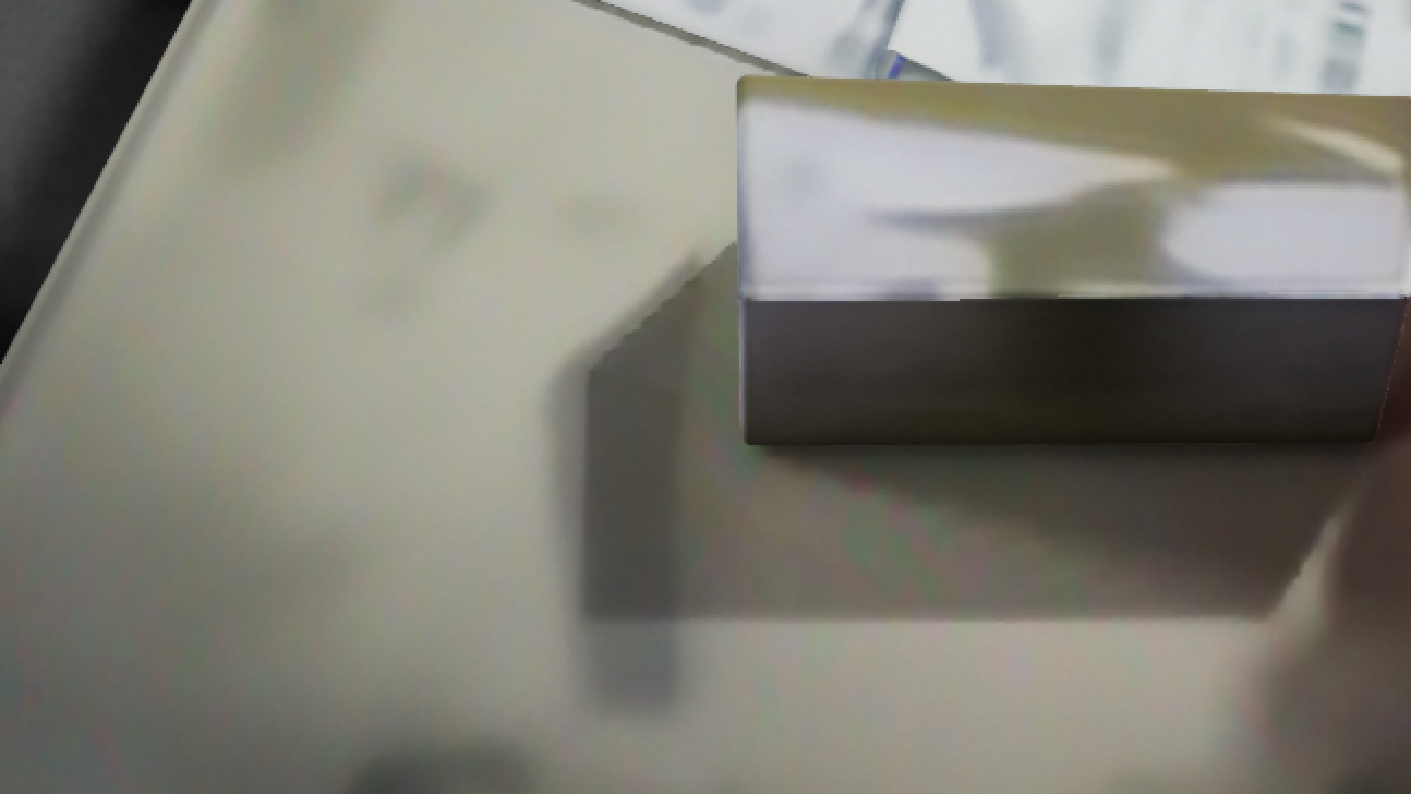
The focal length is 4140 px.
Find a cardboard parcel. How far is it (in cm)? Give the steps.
Position in the image: (1228, 275)
Edges: (1079, 85), (1079, 444)
Size in pixels = 444 - 85 = 359 px
Actual size ≈ 7.7 cm
Depth = focal length · actual size / size in pixels = 4140 · 7.7 / 359 = 88.8 cm
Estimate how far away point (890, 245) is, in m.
0.84
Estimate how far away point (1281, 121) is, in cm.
85.8
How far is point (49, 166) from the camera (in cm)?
158.9
